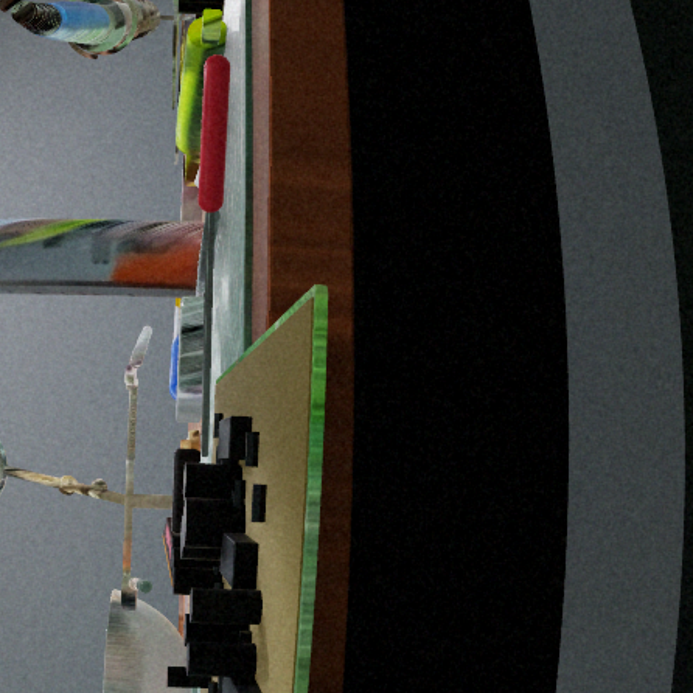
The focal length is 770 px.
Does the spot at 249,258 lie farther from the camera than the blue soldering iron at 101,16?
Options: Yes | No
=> No
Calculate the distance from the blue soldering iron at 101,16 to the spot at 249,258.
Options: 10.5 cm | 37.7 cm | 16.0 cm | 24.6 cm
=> 24.6 cm
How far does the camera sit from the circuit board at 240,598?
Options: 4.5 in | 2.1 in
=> 4.5 in
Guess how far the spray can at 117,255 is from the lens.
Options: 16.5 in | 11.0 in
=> 16.5 in
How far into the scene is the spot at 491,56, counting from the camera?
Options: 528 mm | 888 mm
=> 888 mm
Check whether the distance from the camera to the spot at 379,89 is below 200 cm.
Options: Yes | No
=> Yes
